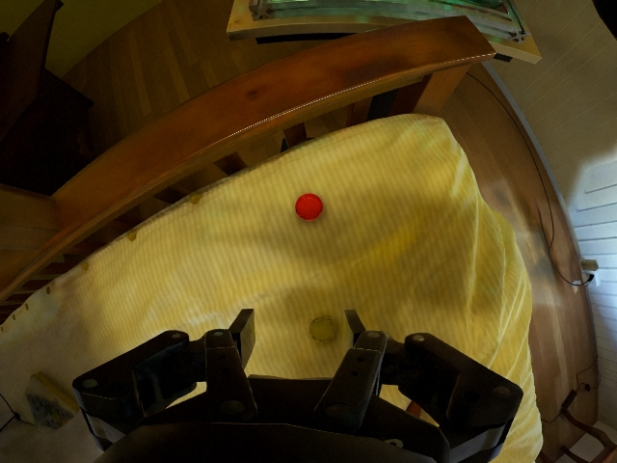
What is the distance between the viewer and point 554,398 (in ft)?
3.183

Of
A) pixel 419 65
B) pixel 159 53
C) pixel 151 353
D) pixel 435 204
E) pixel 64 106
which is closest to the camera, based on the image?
pixel 151 353

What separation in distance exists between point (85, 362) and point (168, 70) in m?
1.536

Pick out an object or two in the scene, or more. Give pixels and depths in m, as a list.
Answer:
- yellow chip (327, 331): 0.332 m
- round game chip (307, 205): 0.324 m

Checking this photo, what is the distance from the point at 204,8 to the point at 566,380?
10.374 ft

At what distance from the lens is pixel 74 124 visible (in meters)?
1.069

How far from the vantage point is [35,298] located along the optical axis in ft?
1.129

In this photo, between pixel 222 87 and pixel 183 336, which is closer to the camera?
pixel 183 336

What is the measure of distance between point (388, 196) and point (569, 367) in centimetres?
174.5

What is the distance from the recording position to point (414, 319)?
0.313 metres

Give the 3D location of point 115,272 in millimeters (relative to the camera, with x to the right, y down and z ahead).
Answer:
(-284, 60, 345)

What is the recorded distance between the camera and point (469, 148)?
1.137 m

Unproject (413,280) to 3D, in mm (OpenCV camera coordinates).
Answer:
(122, 57, 311)

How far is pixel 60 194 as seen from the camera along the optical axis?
0.834ft

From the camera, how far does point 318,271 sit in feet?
1.060

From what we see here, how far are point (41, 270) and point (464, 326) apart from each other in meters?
0.643

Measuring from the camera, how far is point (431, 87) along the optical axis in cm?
31.8
